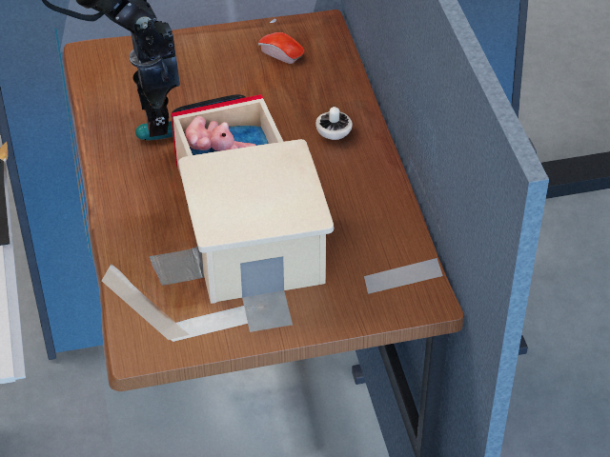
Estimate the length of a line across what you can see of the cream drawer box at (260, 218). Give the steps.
True size ≈ 15.0 cm
Opposite edges: (194, 230), (327, 207)
Apparent size = √((327 - 194)² + (230 - 207)²) = 135 px
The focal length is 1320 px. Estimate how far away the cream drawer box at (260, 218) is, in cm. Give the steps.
Depth = focal length × true size / apparent size = 1320 × 15.0 / 135 = 146.7 cm
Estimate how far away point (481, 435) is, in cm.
151.5
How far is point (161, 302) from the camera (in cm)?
150.5
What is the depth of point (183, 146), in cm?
156.7
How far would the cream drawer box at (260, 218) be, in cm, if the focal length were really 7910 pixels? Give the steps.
Depth = focal length × true size / apparent size = 7910 × 15.0 / 135 = 878.9 cm
